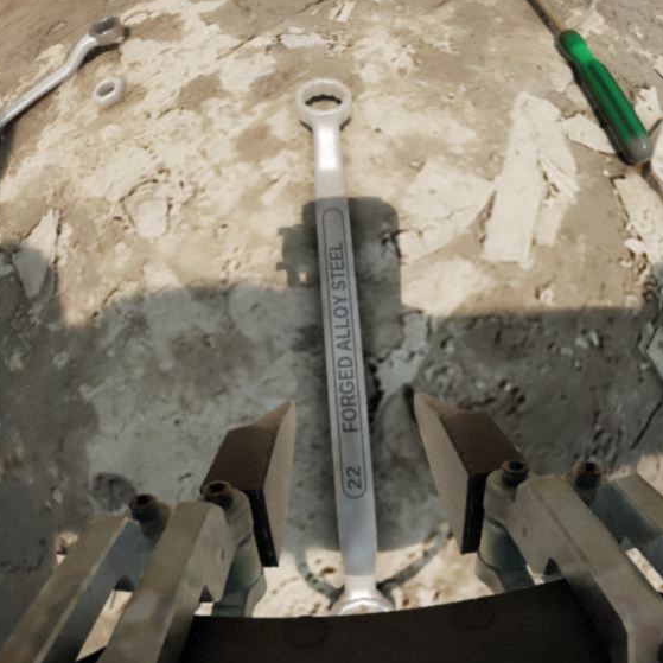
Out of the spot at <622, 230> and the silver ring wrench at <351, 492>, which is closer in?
The silver ring wrench at <351, 492>
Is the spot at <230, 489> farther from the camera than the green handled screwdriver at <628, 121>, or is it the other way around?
The green handled screwdriver at <628, 121>
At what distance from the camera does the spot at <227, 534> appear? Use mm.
About 61 millimetres
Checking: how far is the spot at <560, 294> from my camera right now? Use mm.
About 197 millimetres
